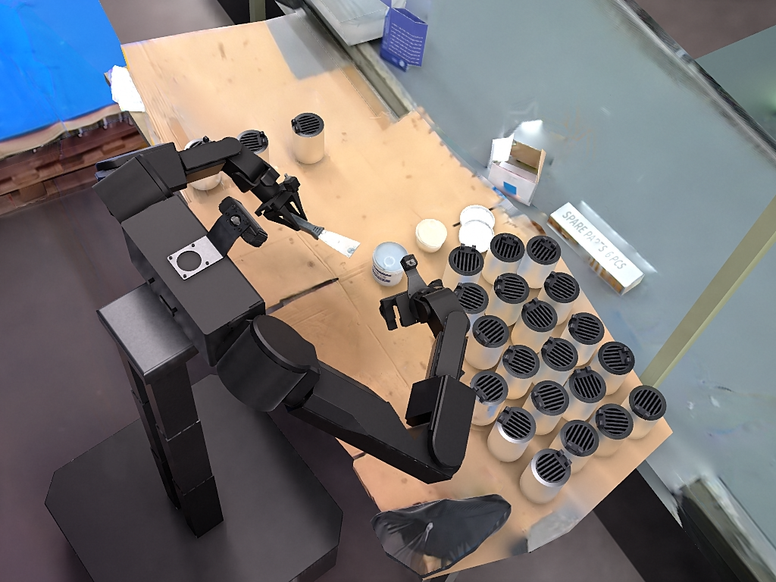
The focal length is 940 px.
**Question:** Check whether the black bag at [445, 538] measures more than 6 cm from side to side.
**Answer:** yes

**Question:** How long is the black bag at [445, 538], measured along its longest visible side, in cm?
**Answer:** 25

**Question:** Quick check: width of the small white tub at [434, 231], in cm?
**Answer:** 8

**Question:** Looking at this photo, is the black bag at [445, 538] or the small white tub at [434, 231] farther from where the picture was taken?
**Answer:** small white tub

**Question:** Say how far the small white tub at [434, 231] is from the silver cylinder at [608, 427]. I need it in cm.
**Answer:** 63

